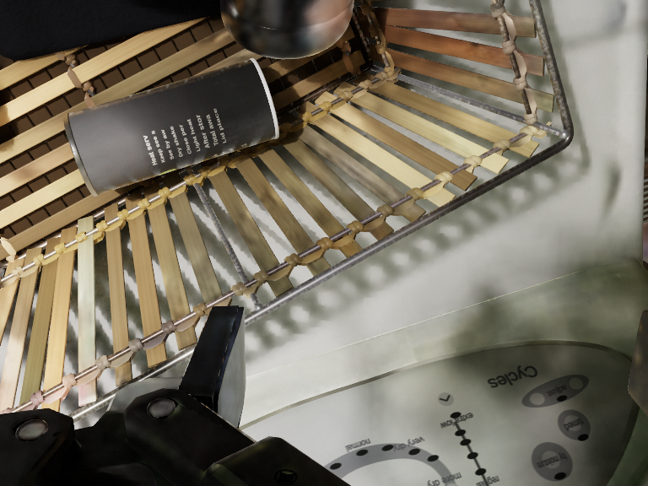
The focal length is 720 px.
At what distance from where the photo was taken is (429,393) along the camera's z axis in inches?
17.19

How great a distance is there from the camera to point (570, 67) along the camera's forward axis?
0.427 metres

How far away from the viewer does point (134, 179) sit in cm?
33.6

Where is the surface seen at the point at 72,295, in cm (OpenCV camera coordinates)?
(-13.8, 2.9, 39.5)

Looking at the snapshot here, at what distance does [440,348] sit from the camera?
0.457m

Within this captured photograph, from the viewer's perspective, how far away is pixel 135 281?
0.402 metres

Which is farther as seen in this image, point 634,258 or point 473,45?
point 634,258

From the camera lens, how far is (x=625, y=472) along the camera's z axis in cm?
40.2

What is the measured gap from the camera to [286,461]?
92mm

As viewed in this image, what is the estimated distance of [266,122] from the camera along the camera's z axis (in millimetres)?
337

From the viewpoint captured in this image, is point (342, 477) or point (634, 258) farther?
point (634, 258)

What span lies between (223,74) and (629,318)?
305 mm

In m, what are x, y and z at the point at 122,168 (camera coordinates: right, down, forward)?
(-0.091, -0.034, 0.326)

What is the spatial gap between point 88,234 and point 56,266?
0.071 ft

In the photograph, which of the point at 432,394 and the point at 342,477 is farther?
the point at 432,394

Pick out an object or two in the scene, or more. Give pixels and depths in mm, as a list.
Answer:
- dark grey cylinder (126,138): 322 mm
- slatted basket (83,70): 341 mm

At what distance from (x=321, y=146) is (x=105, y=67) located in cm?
11.0

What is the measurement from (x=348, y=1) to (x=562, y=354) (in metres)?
0.263
